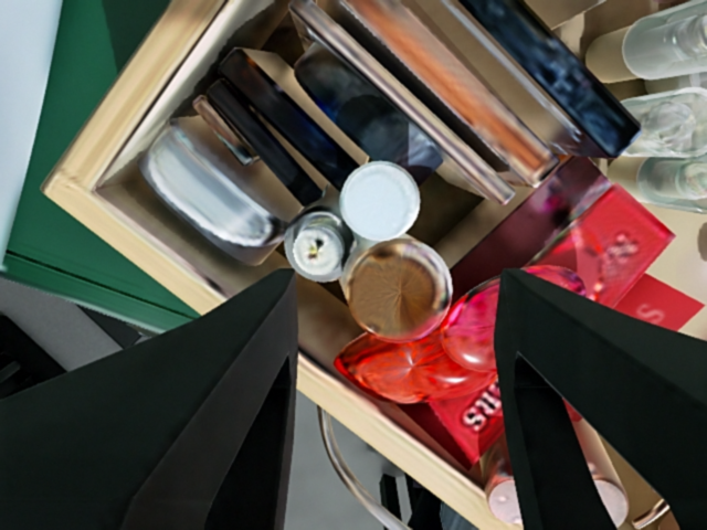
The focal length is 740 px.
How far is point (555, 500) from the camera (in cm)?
9.3
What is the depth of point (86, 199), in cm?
17.3
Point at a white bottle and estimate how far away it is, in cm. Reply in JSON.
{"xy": [371, 208], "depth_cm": 16.0}
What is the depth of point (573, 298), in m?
0.089
